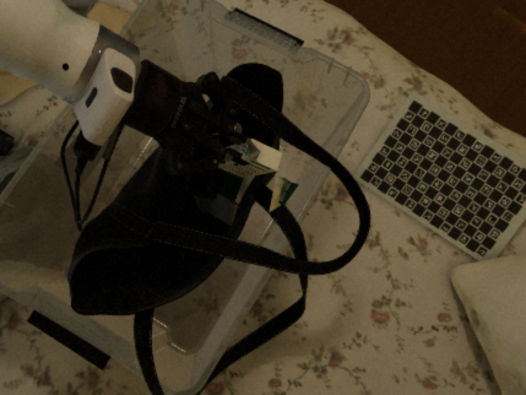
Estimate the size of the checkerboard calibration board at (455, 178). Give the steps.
Real size ≈ 30.7 cm
Opposite edges: (383, 131), (522, 222)
Size in pixels = √((522 - 383)² + (222 - 131)²) = 166 px
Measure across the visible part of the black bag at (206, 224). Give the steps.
Real size ≈ 38.4 cm
Opposite edges: (142, 165), (303, 313)
Size in pixels = √((303 - 142)² + (313 - 165)²) = 219 px
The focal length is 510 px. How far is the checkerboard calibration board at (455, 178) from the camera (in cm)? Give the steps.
Distance from the camera = focal length · real size / size in pixels = 510 · 30.7 / 166 = 94.3 cm
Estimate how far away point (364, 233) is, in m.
0.729
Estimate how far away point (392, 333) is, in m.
0.948
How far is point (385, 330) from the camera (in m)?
0.949
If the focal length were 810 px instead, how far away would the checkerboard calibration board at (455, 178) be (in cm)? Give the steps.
Distance from the camera = focal length · real size / size in pixels = 810 · 30.7 / 166 = 149.8 cm
